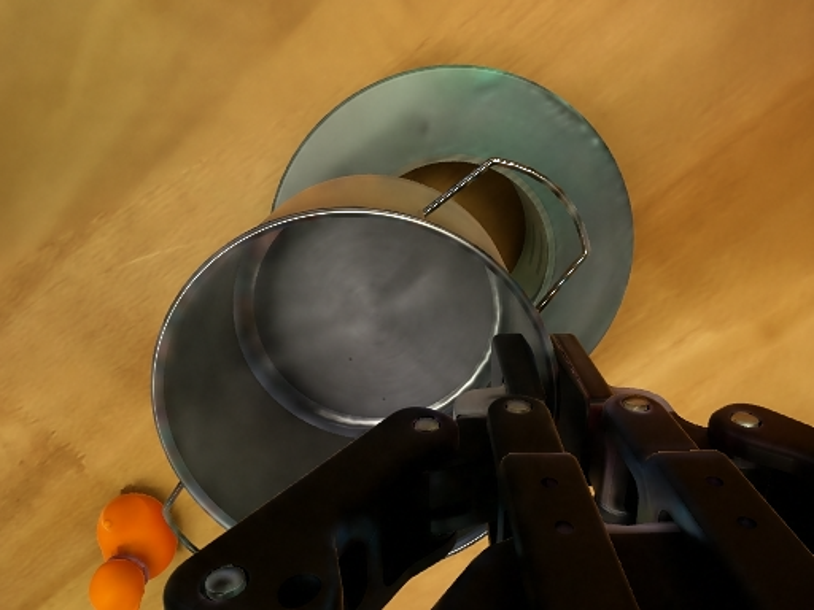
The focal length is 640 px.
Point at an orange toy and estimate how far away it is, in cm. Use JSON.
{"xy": [143, 528], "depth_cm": 31.6}
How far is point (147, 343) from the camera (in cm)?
30.5
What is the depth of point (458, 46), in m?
0.26
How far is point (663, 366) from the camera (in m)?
0.31
